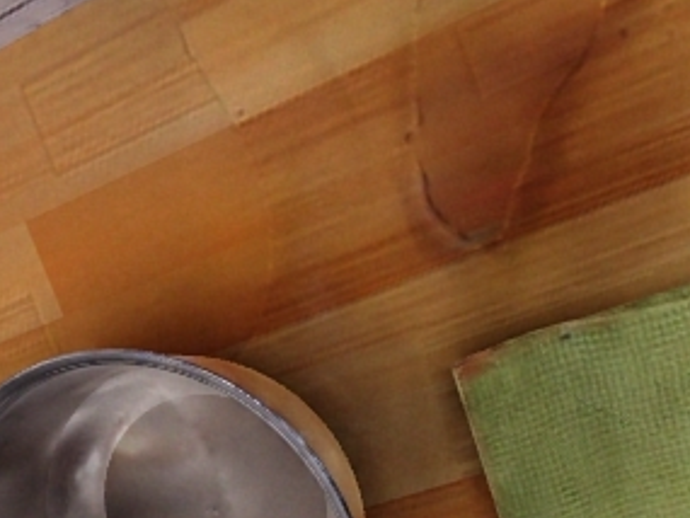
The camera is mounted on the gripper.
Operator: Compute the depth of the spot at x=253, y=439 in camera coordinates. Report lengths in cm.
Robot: 18.6 cm.
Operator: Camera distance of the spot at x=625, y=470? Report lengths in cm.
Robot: 15.5 cm.
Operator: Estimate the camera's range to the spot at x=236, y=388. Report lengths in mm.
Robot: 137 mm.
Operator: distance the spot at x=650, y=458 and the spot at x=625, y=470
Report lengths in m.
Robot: 0.007 m.
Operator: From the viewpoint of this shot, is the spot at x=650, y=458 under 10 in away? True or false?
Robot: True.
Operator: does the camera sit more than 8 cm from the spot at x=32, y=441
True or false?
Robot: True.
